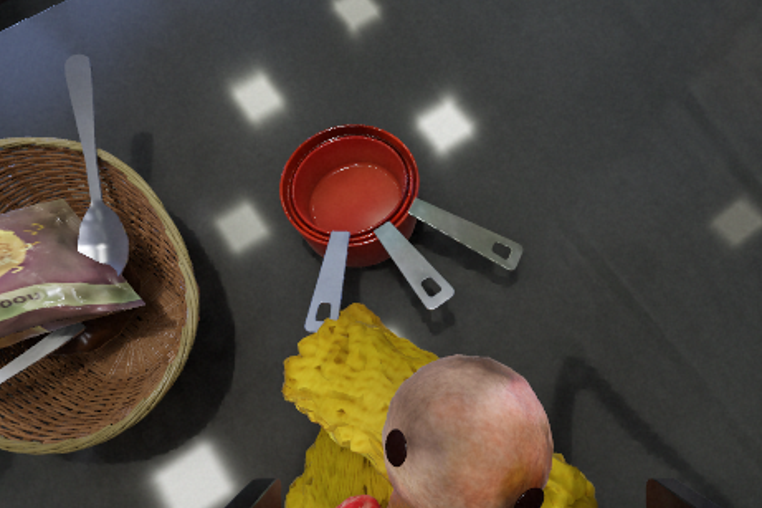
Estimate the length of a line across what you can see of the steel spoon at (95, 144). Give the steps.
True size ≈ 13.1 cm
Endpoints: (89, 59), (104, 263)
Size in pixels = √((104 - 89)² + (263 - 59)²) = 205 px
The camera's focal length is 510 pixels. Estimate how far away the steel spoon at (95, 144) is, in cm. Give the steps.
Distance = focal length · true size / size in pixels = 510 · 13.1 / 205 = 32.6 cm
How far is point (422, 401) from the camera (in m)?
0.205
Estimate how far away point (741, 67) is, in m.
0.412
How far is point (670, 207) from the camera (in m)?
0.374
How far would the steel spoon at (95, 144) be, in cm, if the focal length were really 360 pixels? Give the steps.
Distance = focal length · true size / size in pixels = 360 · 13.1 / 205 = 23.0 cm
